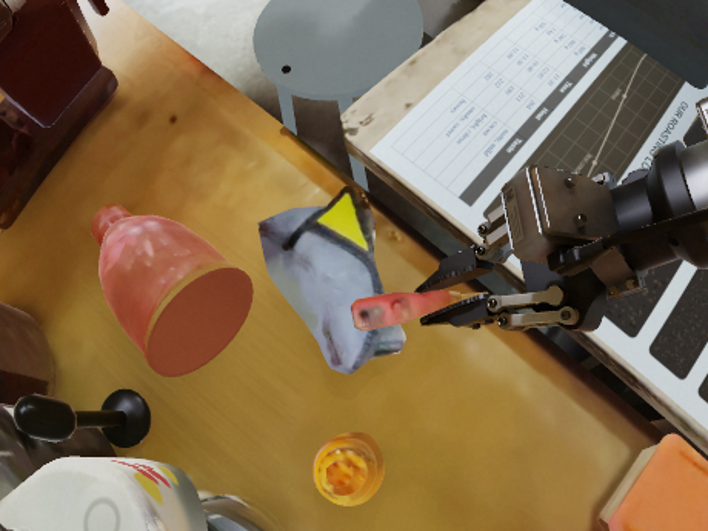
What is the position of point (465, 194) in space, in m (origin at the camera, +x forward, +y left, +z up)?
(0.483, -0.091, 0.059)

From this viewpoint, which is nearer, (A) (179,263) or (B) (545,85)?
(A) (179,263)

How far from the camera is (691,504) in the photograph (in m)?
0.35

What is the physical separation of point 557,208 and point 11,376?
43.5cm

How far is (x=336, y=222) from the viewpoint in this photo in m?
0.49

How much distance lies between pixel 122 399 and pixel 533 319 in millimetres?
352

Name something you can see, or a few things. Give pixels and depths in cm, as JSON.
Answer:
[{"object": "red screwdriver", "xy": [379, 313], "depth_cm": 38.0}, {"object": "grey stool", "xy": [342, 8], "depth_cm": 99.7}]

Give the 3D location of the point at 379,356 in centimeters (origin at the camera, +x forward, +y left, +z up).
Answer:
(46.7, -2.0, -7.1)

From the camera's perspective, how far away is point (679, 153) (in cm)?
26.3

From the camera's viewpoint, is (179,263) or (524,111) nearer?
(179,263)

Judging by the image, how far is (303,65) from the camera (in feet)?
3.16

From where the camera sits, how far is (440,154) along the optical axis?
0.50 metres

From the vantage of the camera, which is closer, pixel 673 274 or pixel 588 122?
pixel 673 274

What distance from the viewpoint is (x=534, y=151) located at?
19.23 inches

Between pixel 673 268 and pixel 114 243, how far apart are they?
44.9 cm

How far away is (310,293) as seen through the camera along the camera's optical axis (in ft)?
1.55

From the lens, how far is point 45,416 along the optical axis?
34.5cm

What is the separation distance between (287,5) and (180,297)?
70.5 centimetres
